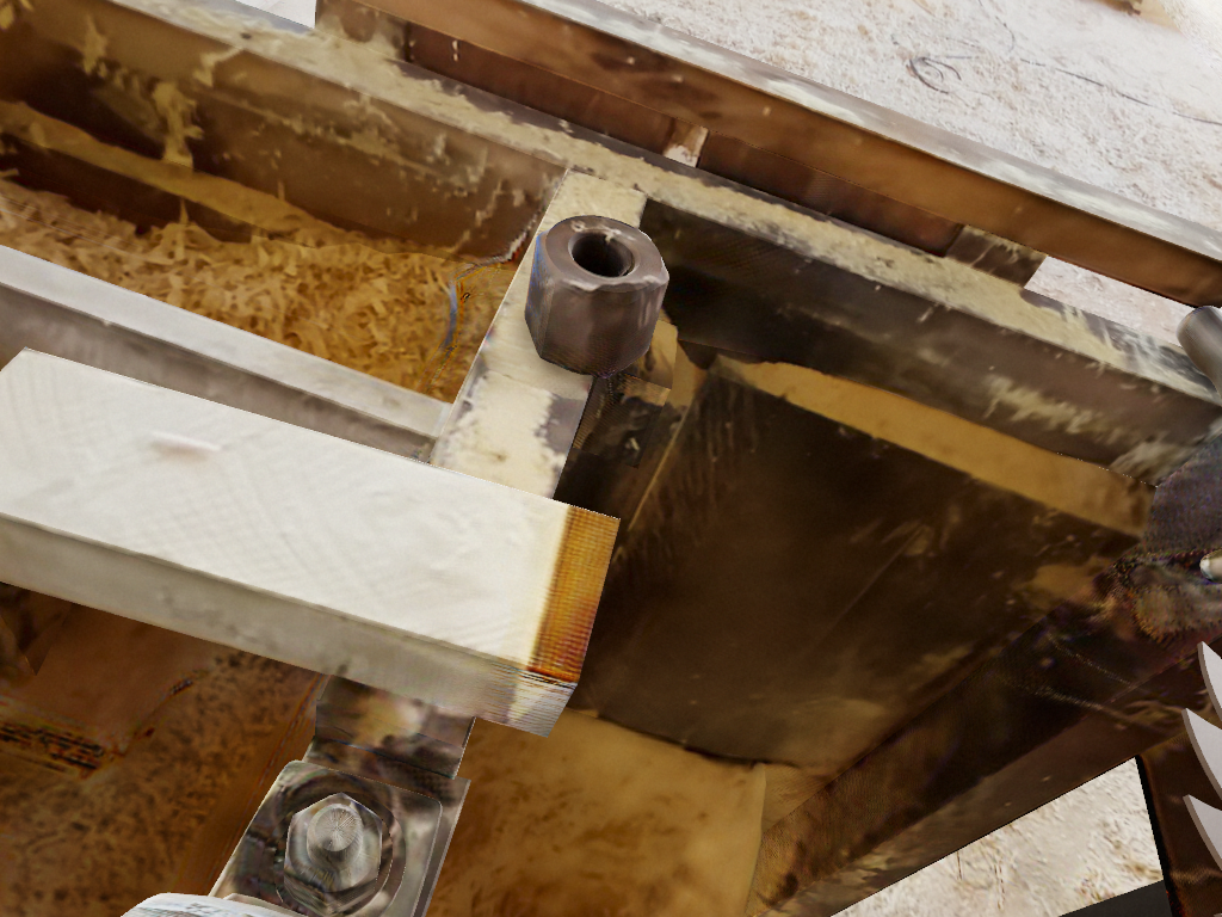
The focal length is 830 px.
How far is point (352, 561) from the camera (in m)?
0.18
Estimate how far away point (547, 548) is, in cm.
19.8
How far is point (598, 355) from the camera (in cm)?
27.8
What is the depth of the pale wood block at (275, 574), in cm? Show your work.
Physical size ~ 5.4 cm
Opposite edges: (253, 654), (316, 432)
Apparent size = sqrt((316 - 253)**2 + (654 - 432)**2) = 231 px
Depth = focal length * physical size / apparent size = 830 * 5.4 / 231 = 19.4 cm
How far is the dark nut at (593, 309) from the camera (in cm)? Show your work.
Physical size ~ 5.6 cm
Opposite edges: (583, 374), (609, 217)
Apparent size = sqrt((609 - 583)**2 + (374 - 217)**2) = 159 px
Depth = focal length * physical size / apparent size = 830 * 5.6 / 159 = 29.2 cm
